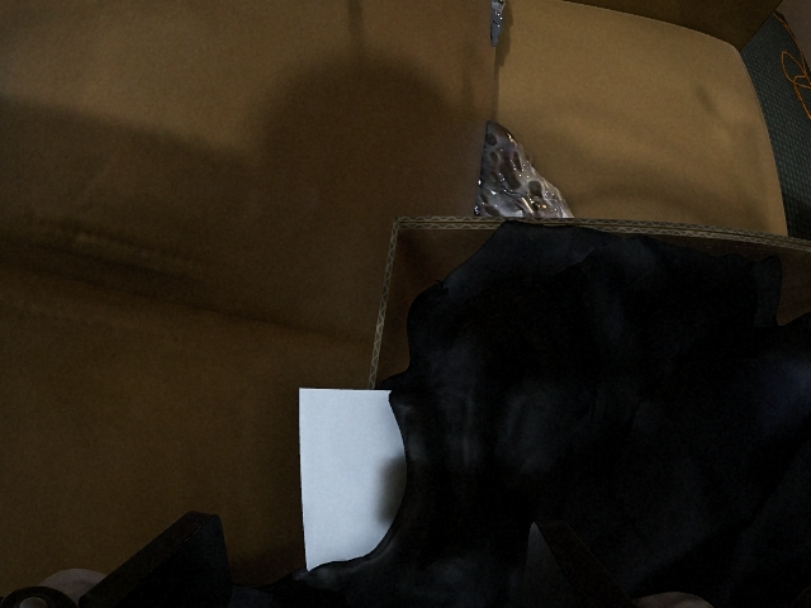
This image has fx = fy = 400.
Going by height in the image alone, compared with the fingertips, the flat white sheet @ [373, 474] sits higher.
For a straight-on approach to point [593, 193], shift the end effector 22.2 cm right and 20.2 cm up.
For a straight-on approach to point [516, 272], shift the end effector 5.6 cm right and 7.2 cm up.
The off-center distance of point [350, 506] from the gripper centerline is 1.5 cm left.
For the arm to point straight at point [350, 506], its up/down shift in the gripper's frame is 2.4 cm down.
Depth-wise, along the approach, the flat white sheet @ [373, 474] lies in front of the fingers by 8.3 cm.
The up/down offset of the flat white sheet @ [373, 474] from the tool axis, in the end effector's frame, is 1.2 cm down.
